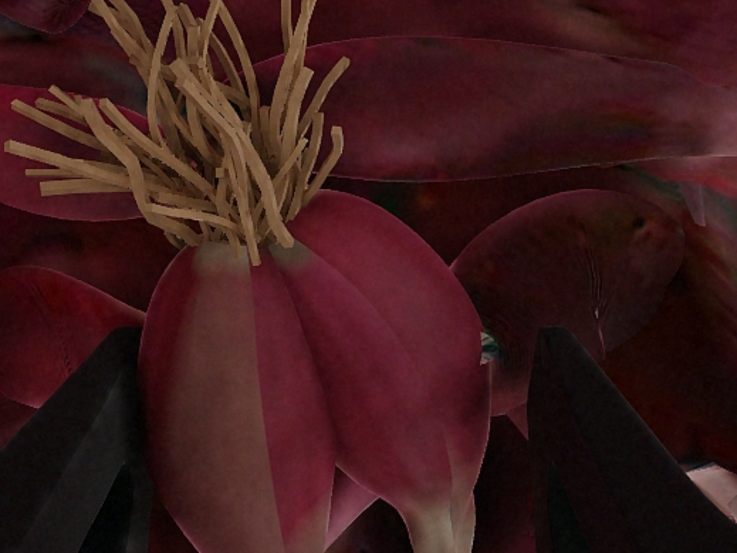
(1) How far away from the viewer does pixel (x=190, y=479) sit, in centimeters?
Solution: 10.1cm
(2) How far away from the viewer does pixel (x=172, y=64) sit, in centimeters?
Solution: 8.8cm
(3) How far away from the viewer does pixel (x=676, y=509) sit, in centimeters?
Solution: 7.9cm
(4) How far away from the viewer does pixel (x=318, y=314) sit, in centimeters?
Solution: 10.1cm
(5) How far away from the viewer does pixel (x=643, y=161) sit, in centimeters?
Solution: 12.3cm
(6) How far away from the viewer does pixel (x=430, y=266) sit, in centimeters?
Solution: 10.6cm
